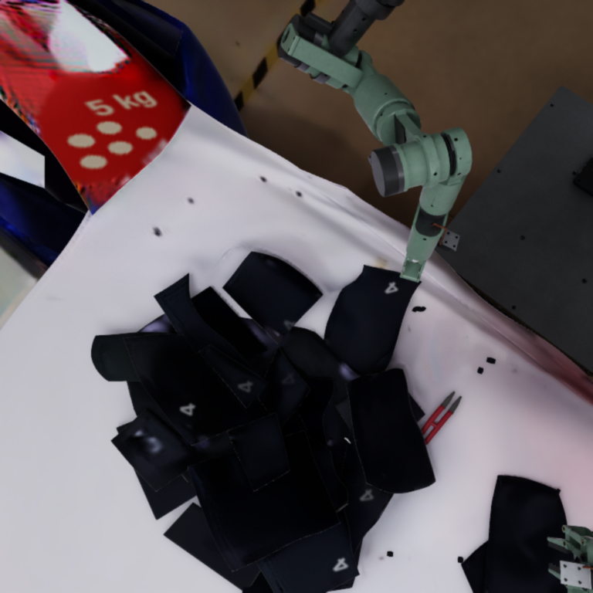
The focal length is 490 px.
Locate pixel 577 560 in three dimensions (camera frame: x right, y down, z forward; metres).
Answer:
(0.503, 0.474, 0.885)

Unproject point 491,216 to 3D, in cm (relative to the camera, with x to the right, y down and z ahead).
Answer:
(52.1, -21.4, 132.0)

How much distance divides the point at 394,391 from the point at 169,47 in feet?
3.729

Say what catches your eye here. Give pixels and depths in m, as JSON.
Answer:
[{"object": "red thread snips", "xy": [445, 418], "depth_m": 0.950}, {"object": "dark cloth", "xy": [387, 299], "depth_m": 0.991}, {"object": "black cloth", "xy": [399, 440], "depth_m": 0.912}, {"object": "red bag", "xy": [74, 100], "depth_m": 1.001}]

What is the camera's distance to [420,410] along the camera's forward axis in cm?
95.7

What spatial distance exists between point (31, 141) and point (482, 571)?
133.3cm

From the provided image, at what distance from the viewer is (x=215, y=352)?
3.131ft

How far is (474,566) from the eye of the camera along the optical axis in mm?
911

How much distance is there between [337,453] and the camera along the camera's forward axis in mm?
935

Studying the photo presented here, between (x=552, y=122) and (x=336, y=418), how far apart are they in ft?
3.266

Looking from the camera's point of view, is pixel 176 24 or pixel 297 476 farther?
pixel 176 24

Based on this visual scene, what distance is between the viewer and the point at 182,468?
0.905 m

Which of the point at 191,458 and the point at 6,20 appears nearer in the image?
the point at 191,458

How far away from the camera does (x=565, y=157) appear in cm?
131.0

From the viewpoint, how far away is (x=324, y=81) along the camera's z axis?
0.773 m

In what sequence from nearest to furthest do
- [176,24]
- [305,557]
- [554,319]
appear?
[305,557]
[176,24]
[554,319]

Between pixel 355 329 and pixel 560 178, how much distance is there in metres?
0.759

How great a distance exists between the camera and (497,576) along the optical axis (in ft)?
2.917
